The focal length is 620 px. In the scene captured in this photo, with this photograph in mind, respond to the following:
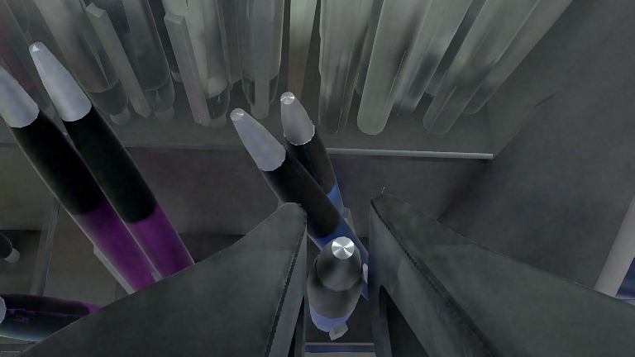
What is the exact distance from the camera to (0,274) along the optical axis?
24.6 cm

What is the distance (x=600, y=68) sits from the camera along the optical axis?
13.1 cm

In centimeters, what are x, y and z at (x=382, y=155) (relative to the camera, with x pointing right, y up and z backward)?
(2.0, 0.7, -19.0)

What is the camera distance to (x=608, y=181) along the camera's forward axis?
0.13m

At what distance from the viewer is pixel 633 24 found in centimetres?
12.0

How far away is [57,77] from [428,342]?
0.10 meters

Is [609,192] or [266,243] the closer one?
[266,243]

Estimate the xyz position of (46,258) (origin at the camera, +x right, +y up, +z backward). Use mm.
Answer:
(-68, -20, -157)

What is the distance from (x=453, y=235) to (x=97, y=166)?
101mm

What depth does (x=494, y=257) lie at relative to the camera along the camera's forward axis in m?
0.07

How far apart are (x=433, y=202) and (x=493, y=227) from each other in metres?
0.04

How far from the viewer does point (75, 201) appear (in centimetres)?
15.9

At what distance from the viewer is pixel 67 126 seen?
0.14 m

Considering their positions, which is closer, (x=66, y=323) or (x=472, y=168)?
(x=66, y=323)

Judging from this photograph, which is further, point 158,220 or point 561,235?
point 158,220

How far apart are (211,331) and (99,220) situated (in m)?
0.13

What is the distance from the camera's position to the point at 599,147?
0.13 metres
